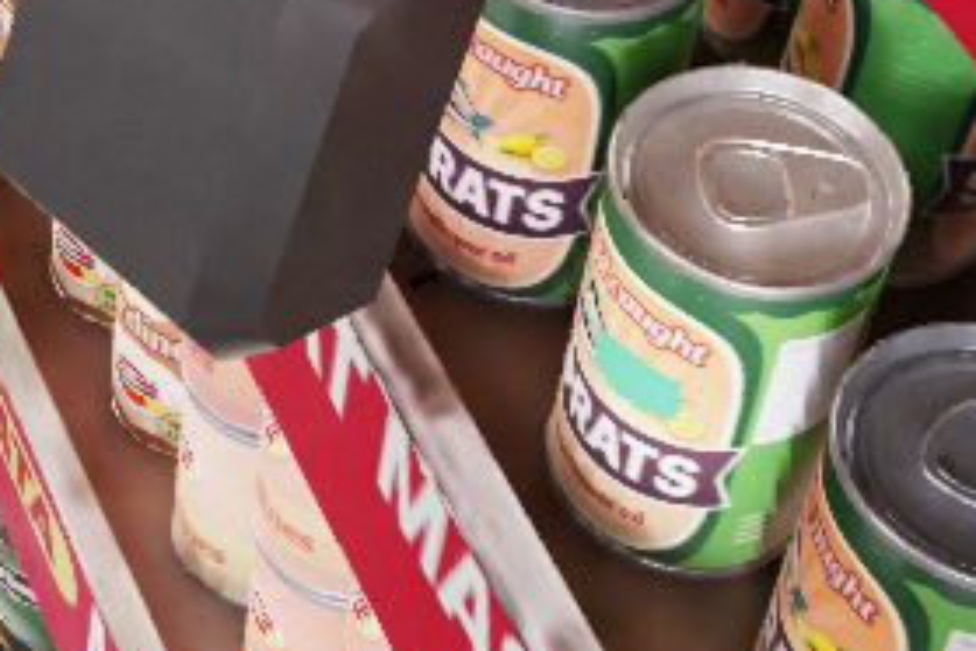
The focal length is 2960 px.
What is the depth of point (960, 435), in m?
0.492
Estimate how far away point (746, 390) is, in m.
0.529
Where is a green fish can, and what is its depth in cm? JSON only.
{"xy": [708, 456], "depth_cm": 54.4}
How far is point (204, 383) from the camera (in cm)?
82.6
